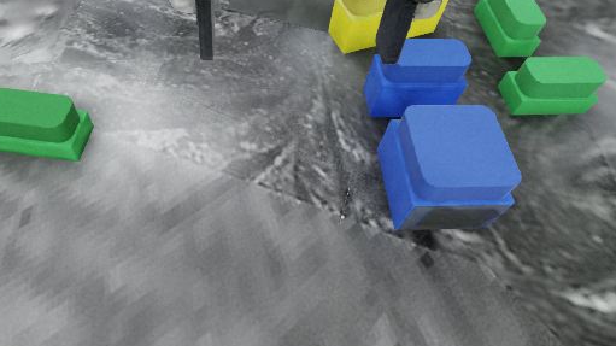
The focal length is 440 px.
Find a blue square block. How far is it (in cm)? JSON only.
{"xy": [422, 158], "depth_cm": 25.6}
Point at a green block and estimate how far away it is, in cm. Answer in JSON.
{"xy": [40, 130], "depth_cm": 28.1}
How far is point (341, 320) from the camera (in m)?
0.255
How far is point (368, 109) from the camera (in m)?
0.346
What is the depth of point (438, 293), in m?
0.266
